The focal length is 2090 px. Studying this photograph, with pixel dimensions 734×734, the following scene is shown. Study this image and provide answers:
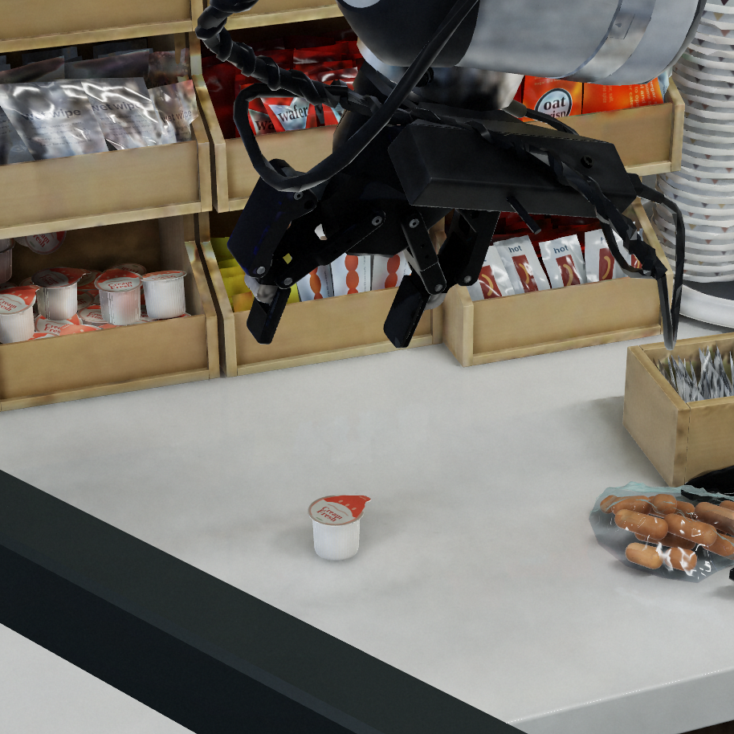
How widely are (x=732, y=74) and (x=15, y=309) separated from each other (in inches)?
21.19

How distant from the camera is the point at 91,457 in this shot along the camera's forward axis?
1402 mm

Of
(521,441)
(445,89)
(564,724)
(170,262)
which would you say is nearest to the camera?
(445,89)

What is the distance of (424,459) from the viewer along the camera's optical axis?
1.398m

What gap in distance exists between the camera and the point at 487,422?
1.441m

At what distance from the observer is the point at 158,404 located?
4.804ft

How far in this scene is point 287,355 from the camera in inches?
59.35

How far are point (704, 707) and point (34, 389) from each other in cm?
52.9

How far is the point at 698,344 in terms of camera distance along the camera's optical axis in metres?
1.412

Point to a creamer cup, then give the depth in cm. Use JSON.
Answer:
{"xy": [339, 523], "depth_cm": 127.6}

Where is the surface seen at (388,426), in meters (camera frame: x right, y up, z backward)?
(0.015, -0.041, -1.436)

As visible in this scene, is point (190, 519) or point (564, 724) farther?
point (190, 519)

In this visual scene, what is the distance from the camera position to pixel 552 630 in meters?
1.229

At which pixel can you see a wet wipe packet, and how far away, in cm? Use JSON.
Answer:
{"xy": [67, 132], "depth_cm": 138.8}

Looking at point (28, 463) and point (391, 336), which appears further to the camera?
point (28, 463)

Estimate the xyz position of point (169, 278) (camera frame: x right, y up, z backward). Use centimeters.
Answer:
(-14.0, 6.3, -148.8)

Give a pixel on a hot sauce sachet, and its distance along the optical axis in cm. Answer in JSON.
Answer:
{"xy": [516, 250], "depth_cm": 153.0}

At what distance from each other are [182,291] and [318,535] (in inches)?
11.09

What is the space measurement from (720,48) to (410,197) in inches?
22.07

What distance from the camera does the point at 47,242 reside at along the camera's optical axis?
1523mm
